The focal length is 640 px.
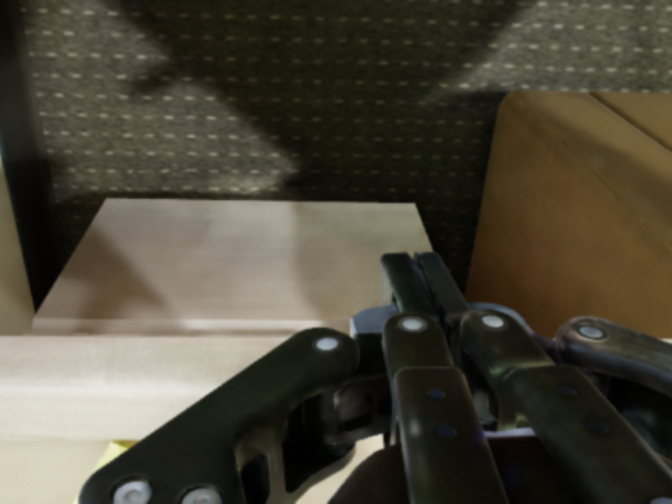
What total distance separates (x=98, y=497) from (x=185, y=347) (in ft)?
0.26

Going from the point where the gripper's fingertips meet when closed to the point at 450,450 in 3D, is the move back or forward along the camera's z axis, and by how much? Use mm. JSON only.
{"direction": "back", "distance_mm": 88}

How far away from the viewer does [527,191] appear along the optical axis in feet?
2.17

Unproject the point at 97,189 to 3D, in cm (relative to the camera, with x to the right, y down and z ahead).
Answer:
(-32.7, -8.5, 86.9)

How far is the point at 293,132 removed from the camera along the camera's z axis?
84.8 cm

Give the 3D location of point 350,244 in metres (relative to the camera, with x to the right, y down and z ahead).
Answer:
(0.016, -0.009, 0.712)

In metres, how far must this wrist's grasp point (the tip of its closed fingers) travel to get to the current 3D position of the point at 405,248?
0.54

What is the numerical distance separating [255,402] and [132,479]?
0.02 metres

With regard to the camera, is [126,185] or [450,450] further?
[126,185]

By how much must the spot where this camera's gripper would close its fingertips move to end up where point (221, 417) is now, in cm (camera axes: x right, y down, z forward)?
(-3.9, 1.8, -7.5)

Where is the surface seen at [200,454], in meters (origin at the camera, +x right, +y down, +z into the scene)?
(-0.020, 0.030, 0.094)

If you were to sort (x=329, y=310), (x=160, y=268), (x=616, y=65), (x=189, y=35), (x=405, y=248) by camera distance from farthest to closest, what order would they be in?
1. (x=616, y=65)
2. (x=189, y=35)
3. (x=405, y=248)
4. (x=160, y=268)
5. (x=329, y=310)

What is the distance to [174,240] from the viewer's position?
70.1 cm

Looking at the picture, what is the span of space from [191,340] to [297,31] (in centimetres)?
68.4

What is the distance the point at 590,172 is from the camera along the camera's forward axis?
536 millimetres

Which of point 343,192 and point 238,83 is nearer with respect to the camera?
point 238,83

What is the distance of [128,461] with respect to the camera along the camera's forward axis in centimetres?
9.2

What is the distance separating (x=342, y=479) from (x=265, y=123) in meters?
0.71

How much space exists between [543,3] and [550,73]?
89 millimetres

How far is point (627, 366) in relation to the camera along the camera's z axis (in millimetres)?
118

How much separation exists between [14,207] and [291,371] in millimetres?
744

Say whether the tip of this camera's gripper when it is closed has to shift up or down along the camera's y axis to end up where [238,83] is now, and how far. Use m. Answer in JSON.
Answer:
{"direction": "up", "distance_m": 0.224}

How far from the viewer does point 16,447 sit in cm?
16.3

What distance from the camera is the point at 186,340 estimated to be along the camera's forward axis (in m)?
0.17

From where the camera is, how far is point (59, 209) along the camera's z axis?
879mm

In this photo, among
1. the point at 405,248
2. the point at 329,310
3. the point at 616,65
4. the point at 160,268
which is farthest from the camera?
the point at 616,65

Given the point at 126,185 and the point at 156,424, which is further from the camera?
the point at 126,185
